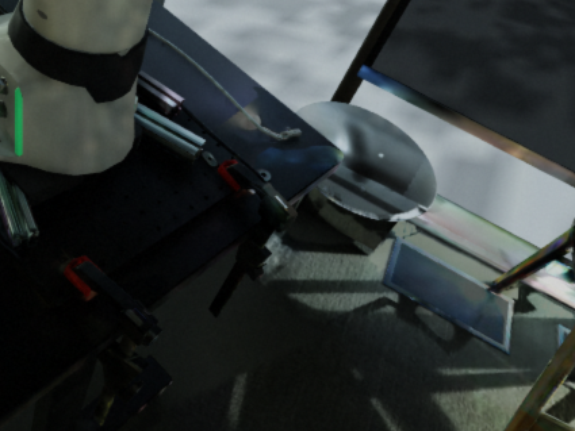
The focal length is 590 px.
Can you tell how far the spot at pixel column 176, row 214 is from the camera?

About 24.7 inches

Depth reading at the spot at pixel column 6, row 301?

About 19.8 inches

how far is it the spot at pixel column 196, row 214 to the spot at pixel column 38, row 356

About 8.9 inches

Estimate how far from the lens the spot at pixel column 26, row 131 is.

About 20.7 inches

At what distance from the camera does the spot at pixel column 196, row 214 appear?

About 25.1 inches

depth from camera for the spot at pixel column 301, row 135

About 32.1 inches

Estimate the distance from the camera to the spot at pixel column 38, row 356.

About 19.2 inches

